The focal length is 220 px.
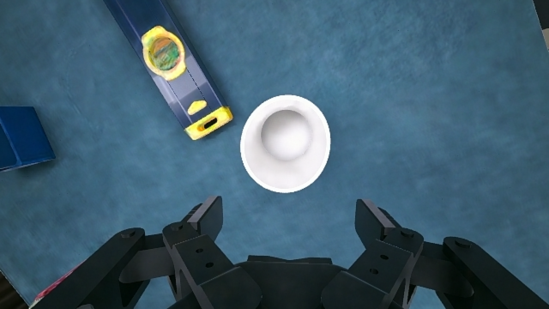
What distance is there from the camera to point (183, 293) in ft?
0.266

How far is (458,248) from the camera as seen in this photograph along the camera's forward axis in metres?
0.086

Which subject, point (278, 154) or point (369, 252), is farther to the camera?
point (278, 154)

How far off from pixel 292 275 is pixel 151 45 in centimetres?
23.8

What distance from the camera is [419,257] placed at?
0.297ft

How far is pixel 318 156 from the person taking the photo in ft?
0.616

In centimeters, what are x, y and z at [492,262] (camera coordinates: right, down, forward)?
(7.6, 3.8, 7.9)

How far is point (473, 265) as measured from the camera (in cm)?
7.7

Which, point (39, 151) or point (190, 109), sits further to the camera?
point (39, 151)

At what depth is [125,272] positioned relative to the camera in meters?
0.093

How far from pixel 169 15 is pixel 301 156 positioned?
18.5 centimetres

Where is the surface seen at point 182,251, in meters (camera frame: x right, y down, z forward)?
(-0.031, 0.033, 0.076)

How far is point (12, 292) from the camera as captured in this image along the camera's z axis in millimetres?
520

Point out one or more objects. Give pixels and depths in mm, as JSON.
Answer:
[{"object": "white paper cup", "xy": [292, 161], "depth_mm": 239}]

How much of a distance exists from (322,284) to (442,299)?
0.195 ft

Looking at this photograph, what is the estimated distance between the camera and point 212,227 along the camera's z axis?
0.127 m

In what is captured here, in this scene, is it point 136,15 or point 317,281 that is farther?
point 136,15

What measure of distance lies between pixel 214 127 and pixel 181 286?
168mm
